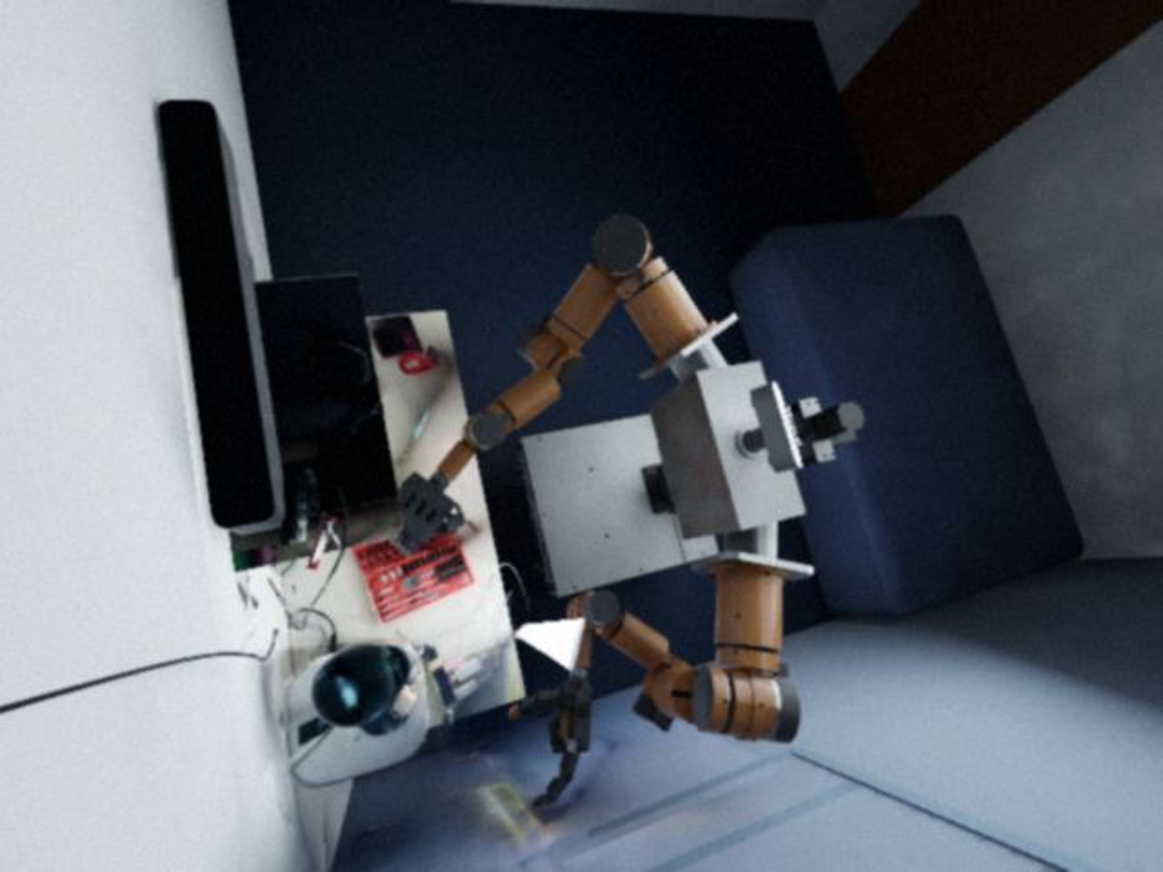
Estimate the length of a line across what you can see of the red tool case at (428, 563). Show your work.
Real size ~ 24.5 cm
Opposite edges: (365, 587), (463, 551)
Size in the image = sqrt((463 - 365)**2 + (587 - 551)**2) = 104 px
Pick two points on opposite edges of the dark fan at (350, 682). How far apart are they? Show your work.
Real size ~ 13.9 cm
Opposite edges: (346, 647), (356, 726)
Size in the image = sqrt((356 - 346)**2 + (726 - 647)**2) = 80 px
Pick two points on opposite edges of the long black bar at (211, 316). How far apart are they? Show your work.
Real size ~ 12.9 cm
Opposite edges: (185, 320), (257, 310)
Size in the image = sqrt((257 - 185)**2 + (320 - 310)**2) = 73 px
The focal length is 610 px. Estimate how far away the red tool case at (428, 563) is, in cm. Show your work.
Distance from the camera = focal length * real size / size in the image = 610 * 24.5 / 104 = 143.7 cm
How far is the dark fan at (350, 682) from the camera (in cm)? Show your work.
Distance from the camera = focal length * real size / size in the image = 610 * 13.9 / 80 = 106.0 cm
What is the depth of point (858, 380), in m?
2.453
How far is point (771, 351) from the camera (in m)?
2.649
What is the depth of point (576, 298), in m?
1.434
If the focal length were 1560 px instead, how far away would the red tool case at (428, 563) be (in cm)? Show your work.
Distance from the camera = focal length * real size / size in the image = 1560 * 24.5 / 104 = 367.5 cm
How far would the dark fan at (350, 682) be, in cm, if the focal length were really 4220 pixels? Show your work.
Distance from the camera = focal length * real size / size in the image = 4220 * 13.9 / 80 = 733.2 cm
